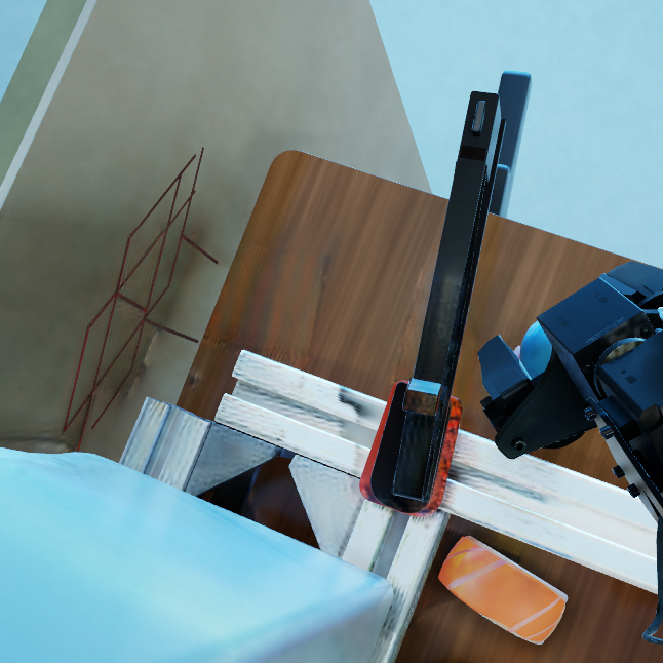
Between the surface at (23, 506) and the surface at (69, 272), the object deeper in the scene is the surface at (69, 272).
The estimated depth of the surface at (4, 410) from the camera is 45.3 cm.
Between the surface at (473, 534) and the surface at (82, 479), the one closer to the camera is the surface at (82, 479).
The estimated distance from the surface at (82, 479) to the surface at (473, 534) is 20.9 cm.
